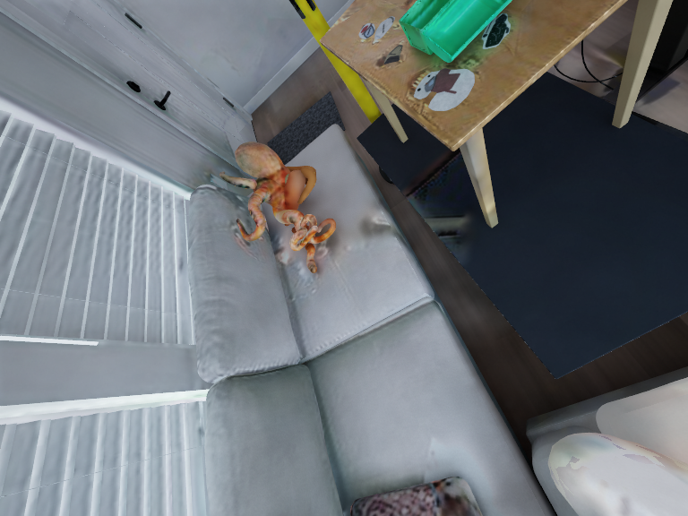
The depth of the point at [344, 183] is 1.3 metres.
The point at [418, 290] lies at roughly 1.0 metres from the camera.
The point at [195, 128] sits 1.9 metres from the camera.
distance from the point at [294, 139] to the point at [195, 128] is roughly 0.8 metres
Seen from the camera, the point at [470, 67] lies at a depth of 0.5 metres.
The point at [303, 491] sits 0.8 metres from the camera.
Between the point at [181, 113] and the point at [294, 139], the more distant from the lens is the point at [294, 139].
